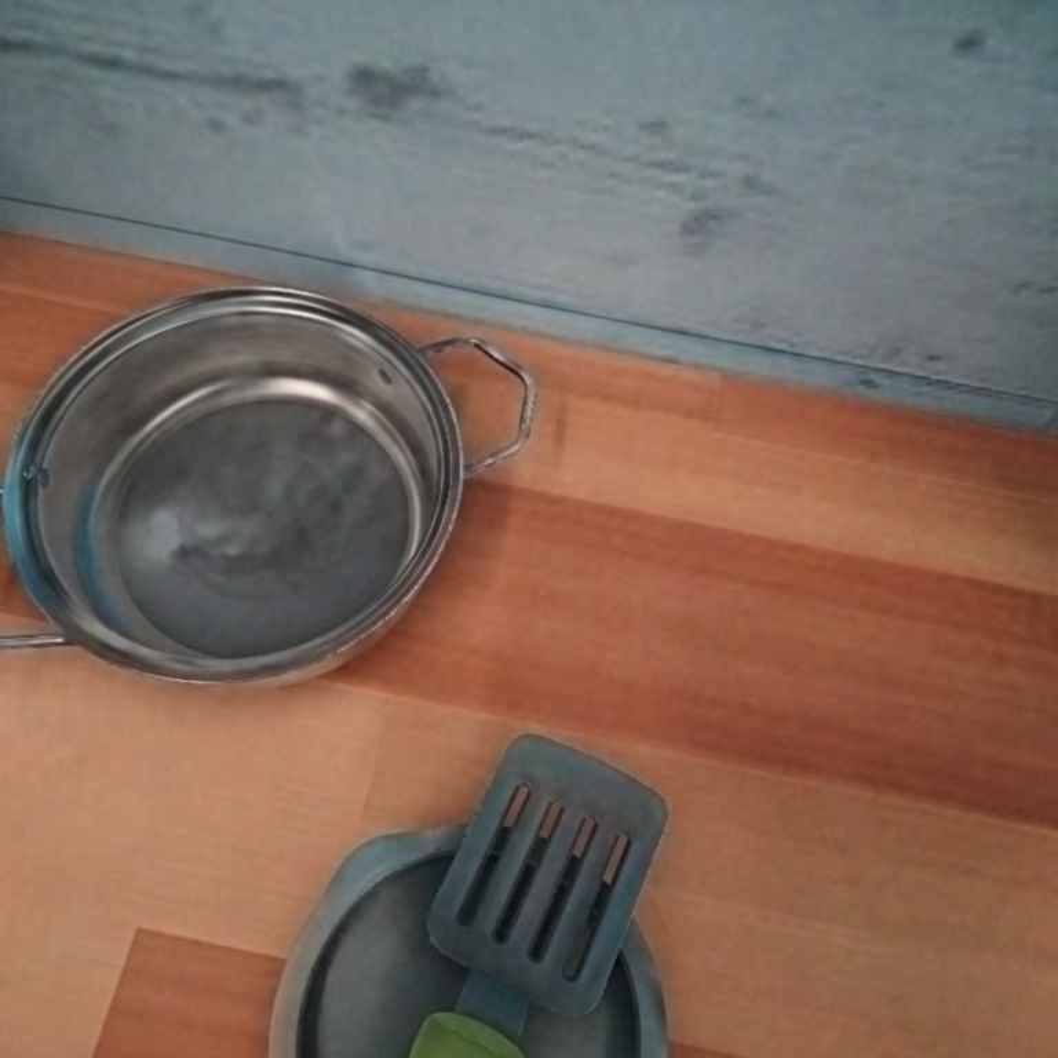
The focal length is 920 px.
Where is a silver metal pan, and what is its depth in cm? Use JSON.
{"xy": [201, 485], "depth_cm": 23.2}
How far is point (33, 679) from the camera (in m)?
0.21
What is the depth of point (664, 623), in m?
0.23
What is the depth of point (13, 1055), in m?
0.18
